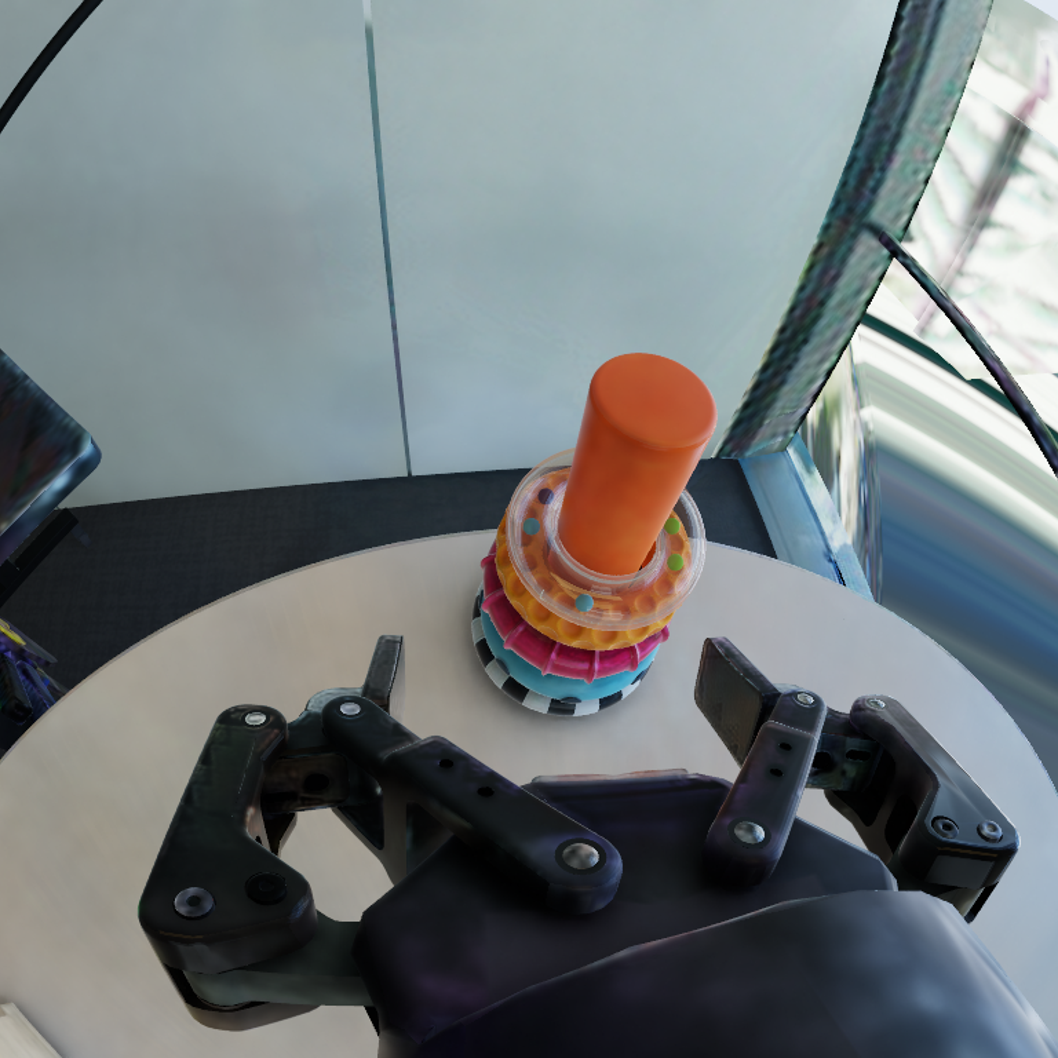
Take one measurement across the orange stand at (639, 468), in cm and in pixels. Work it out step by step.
Real size ≈ 3.8 cm
Edge pixels: (577, 437), (683, 490)
Apparent size = √((683 - 577)² + (490 - 437)²) = 119 px
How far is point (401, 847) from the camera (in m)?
0.091
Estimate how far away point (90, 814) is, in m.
0.260
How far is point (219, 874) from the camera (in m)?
0.064
